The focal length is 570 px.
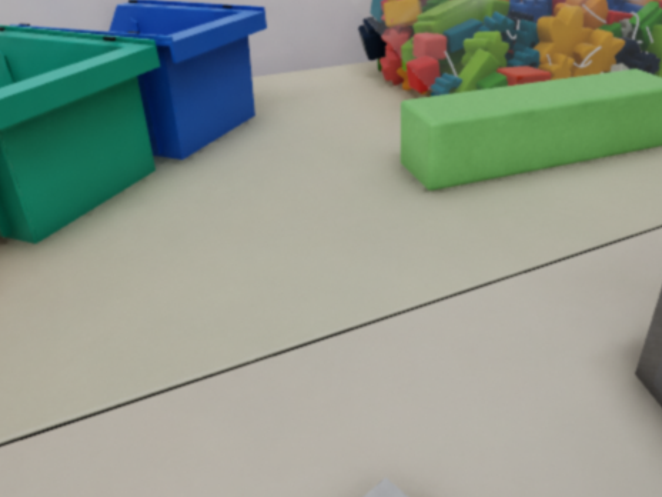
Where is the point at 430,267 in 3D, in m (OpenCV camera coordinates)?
(0.048, 0.009, 0.267)

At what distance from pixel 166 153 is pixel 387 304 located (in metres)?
0.214

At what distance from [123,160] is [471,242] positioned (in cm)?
20.9

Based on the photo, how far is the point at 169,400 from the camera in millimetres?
209

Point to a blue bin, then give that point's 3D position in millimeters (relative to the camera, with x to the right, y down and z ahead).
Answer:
(199,67), at (-84, -118, 381)

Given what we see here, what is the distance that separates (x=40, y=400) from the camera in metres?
0.214

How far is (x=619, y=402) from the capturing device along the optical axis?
190mm

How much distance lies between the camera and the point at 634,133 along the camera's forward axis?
35.5 cm

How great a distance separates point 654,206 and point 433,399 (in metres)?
0.196

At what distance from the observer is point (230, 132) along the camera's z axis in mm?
432

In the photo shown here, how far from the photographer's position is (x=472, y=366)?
0.211 m

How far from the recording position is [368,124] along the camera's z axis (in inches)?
17.03

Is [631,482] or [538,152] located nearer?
[631,482]

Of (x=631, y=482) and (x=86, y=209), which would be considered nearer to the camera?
(x=631, y=482)

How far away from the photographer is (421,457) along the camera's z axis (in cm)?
17.9

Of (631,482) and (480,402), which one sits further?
(480,402)

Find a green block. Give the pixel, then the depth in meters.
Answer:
[587, 129], 0.342 meters

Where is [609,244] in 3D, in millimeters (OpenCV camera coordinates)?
(142, -2, 274)

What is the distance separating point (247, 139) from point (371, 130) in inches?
3.58
